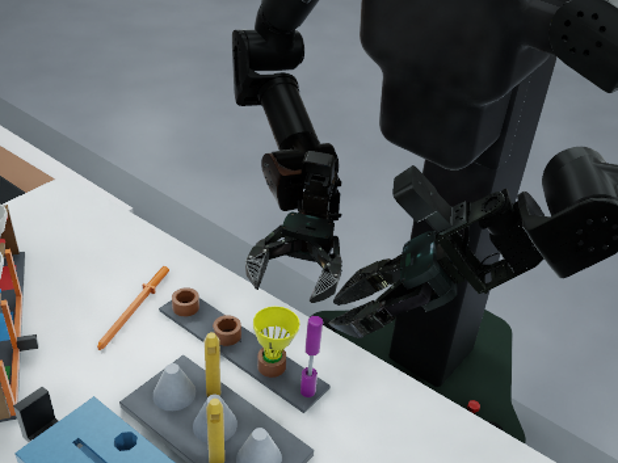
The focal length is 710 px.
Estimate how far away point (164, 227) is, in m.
2.517
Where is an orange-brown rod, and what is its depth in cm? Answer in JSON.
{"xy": [159, 277], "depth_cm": 117.4}
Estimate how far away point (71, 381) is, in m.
1.007
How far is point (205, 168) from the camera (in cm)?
282.8
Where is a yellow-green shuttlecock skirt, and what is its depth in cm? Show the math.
Position in the image: (285, 322)
Edges: (255, 314), (291, 343)
Size in the image = √((291 - 255)² + (343 - 314)²) = 46 px
Actual size ≈ 6.9 cm
Depth = focal length · actual size / size in the image = 710 · 6.9 / 46 = 106.5 cm
